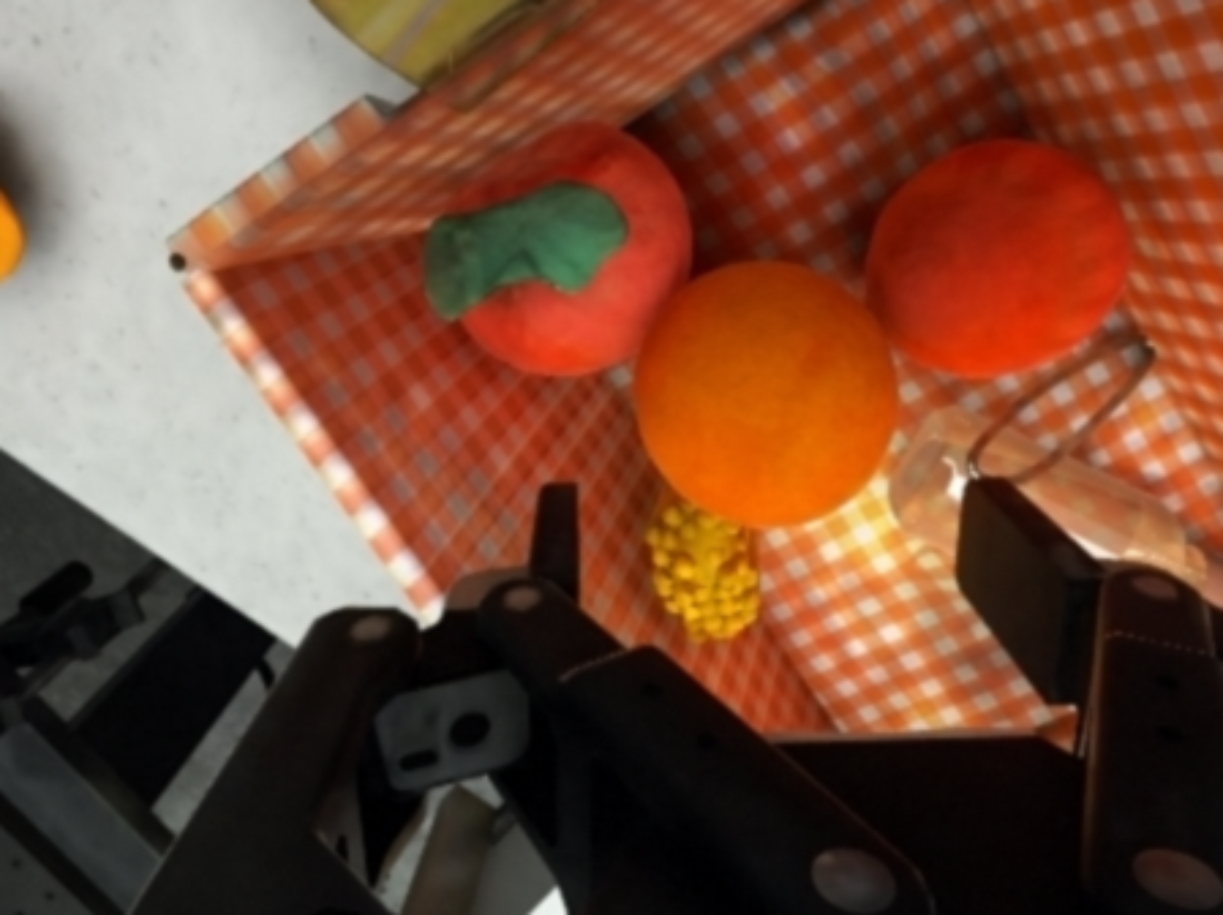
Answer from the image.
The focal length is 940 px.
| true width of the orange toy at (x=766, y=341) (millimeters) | 56 |
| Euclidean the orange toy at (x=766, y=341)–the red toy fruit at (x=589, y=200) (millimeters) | 46 |
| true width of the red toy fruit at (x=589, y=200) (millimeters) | 49 |
